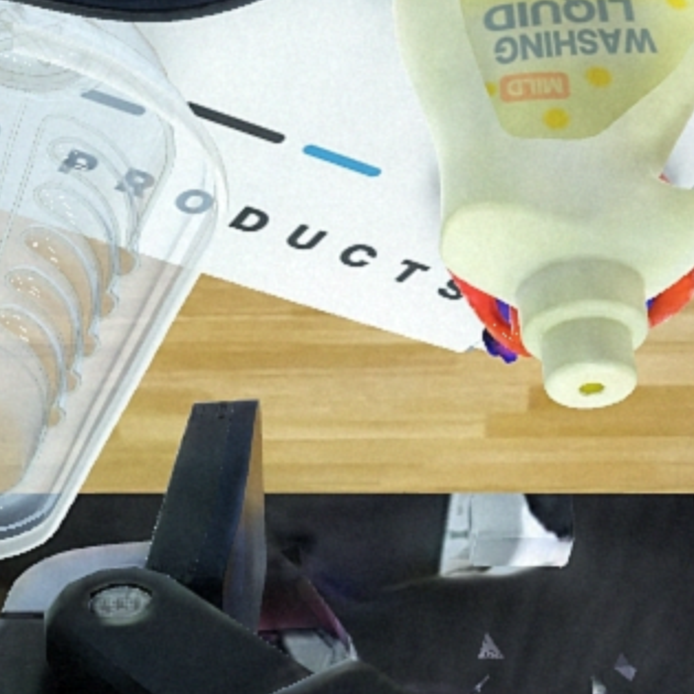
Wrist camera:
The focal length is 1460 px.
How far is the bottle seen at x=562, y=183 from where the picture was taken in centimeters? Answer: 21.9 cm.
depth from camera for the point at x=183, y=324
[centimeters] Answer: 61.5 cm.
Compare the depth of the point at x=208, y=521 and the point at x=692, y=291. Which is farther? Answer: The point at x=692, y=291.
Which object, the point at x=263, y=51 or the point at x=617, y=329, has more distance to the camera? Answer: The point at x=263, y=51.
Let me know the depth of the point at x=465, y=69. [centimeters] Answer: 23.3 cm.
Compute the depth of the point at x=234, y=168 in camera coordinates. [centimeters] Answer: 32.6 cm.
